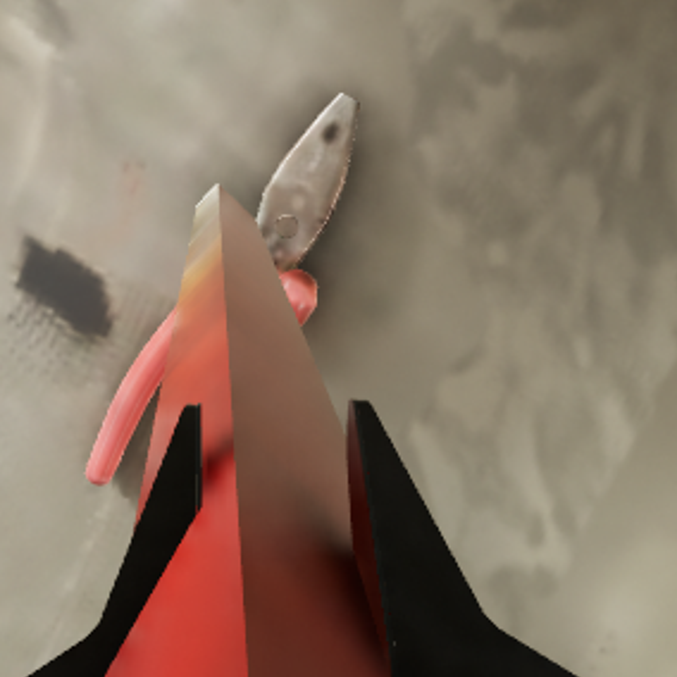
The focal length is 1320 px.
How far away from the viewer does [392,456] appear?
0.110m

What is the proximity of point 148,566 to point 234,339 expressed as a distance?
0.243ft

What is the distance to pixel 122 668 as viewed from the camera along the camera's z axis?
3.36 inches

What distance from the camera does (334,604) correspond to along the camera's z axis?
0.094 m

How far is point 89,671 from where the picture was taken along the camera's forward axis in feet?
0.288

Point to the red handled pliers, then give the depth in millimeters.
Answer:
(292,220), 549 millimeters

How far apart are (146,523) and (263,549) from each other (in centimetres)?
1.5

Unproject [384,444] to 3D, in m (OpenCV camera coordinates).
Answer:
(0.004, 0.009, 0.112)

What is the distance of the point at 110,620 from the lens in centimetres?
9.2

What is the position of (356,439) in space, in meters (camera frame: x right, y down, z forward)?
(0.001, 0.008, 0.113)

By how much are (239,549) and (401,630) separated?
0.049ft

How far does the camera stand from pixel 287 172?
1.792 feet

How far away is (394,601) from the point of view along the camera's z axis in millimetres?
96

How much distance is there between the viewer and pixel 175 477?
0.106 metres
